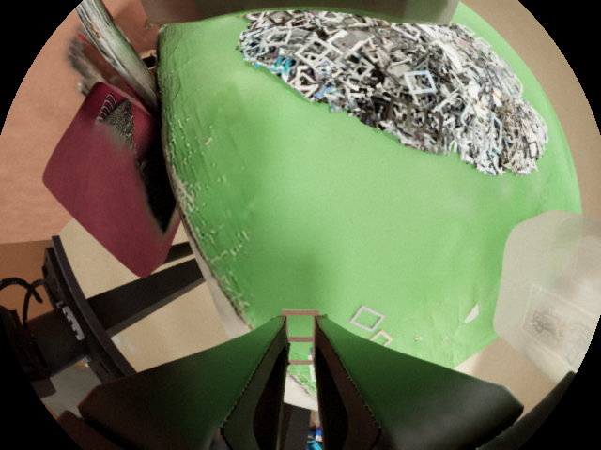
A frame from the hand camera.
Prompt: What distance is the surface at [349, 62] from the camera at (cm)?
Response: 10.1

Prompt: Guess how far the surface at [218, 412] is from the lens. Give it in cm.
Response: 1.7

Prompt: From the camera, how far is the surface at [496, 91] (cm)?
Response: 9.1

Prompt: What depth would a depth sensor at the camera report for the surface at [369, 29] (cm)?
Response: 9.5

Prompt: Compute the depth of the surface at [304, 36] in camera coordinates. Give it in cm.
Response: 9.9

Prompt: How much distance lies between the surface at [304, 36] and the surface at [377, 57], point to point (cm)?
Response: 4.7

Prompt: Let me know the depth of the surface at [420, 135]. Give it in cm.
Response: 10.5

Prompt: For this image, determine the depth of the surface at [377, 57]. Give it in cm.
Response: 9.8

